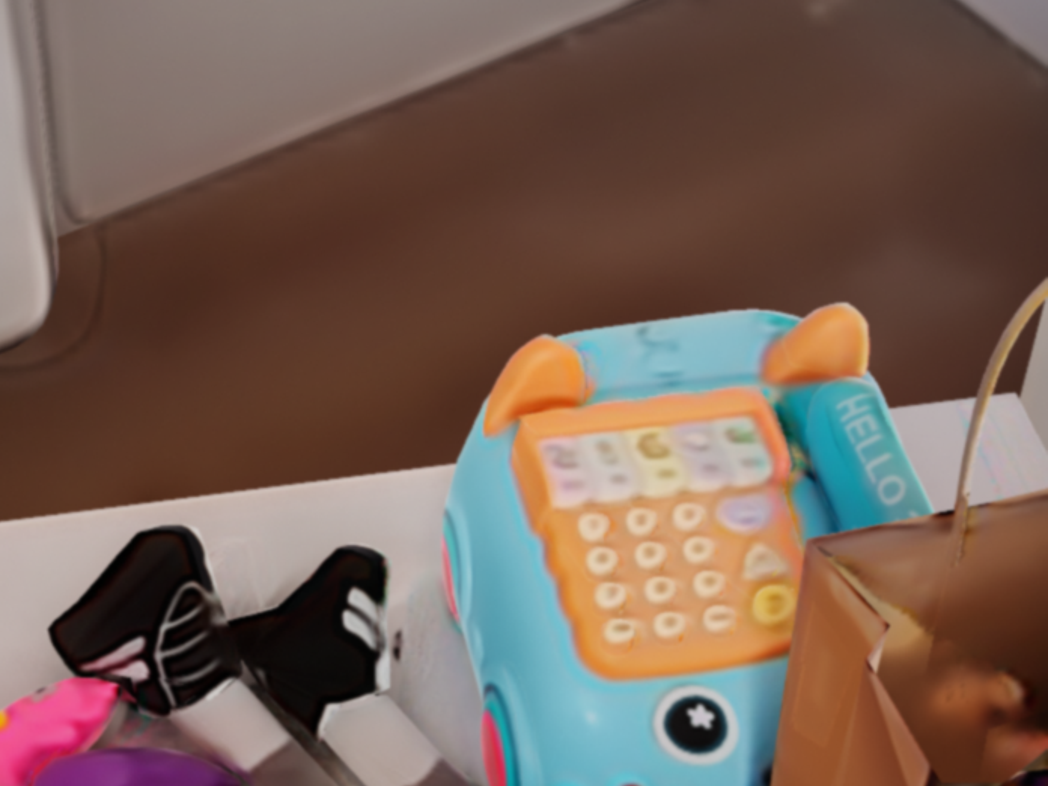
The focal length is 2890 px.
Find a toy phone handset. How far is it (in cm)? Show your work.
Position in the image: (863, 463)
Opposite edges: (814, 477), (898, 439)
Apparent size = sqrt((898 - 814)^2 + (477 - 439)^2) = 92 px
Physical size ≈ 2.7 cm
Distance from the camera = focal length * physical size / apparent size = 2890 * 2.7 / 92 = 84.8 cm
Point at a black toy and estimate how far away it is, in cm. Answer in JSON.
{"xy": [309, 648], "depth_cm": 86.0}
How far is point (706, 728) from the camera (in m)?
0.808
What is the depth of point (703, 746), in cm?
80.9
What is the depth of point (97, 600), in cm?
86.3
